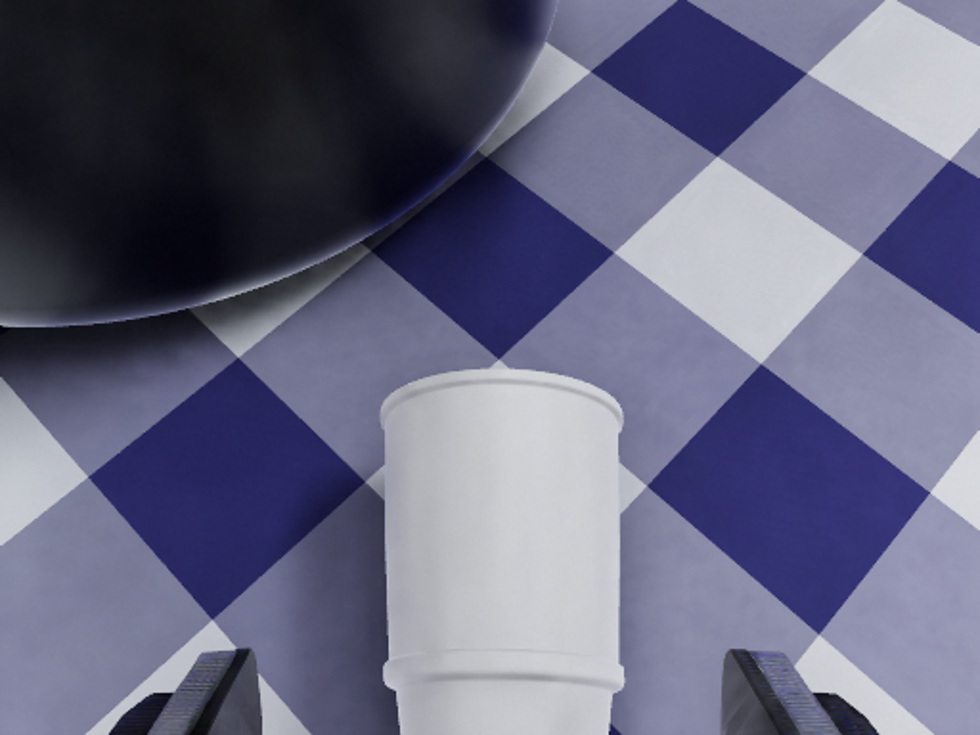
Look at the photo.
How much further along its pointing direction must the tool tip go to reach the level of the surface at (688,138) (cm)? Use a full sentence. -> Projected onto the approach axis, the distance from the fingertips to the surface at (688,138) comes to 12.6 cm.
Horizontal and vertical move so the jaws point at the surface at (381,146) (cm)? Use a full sentence. -> The horizontal and vertical correction to target the surface at (381,146) is 2.2 cm left and 7.7 cm up.
How far must the end effector move forward until its tips are level with the surface at (975,556) (cm)? Use a full sentence. -> The forward offset of the surface at (975,556) from the gripper's fingertips along the tool axis is 5.7 cm.
How far forward until the jaws are level with the white container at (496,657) (cm)? Use a full sentence. -> The approach-axis offset between the TCP and the white container is 1.1 cm.
Need to know: does aligning with the surface at (975,556) require a leftward move of the jaws? -> Nope
Sideways move to line up with the surface at (688,138), please. (in cm) Use a full sentence. -> The arm's lateral step to align the jaws with the surface at (688,138) is 5.1 cm right.
